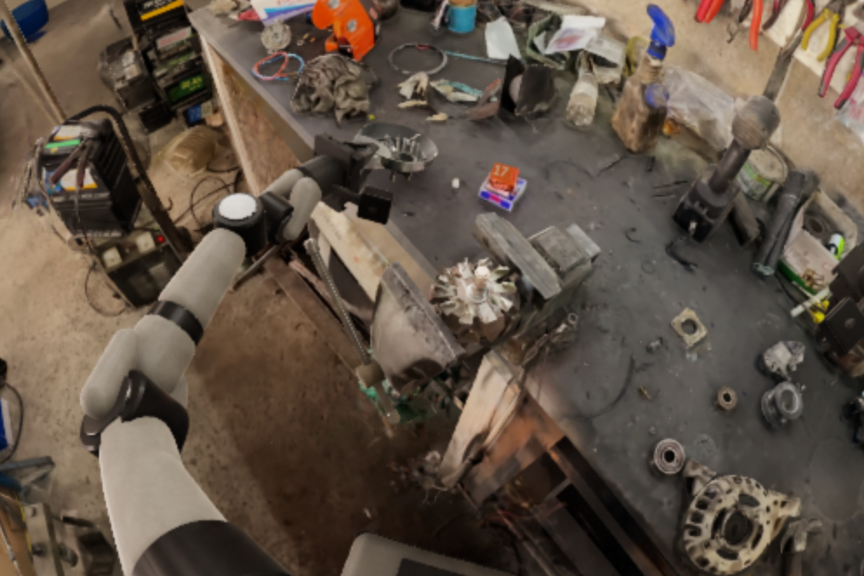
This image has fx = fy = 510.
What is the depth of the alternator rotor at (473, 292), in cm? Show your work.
Actual span ≈ 9.1 cm
Edge pixels: (455, 266), (504, 334)
Apparent span = √((504 - 455)² + (334 - 266)²) = 84 px
Distance from the camera = focal length × actual span / apparent span = 510 × 9.1 / 84 = 55.2 cm
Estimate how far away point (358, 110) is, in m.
0.888
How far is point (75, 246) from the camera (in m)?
2.004
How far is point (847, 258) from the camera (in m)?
0.361
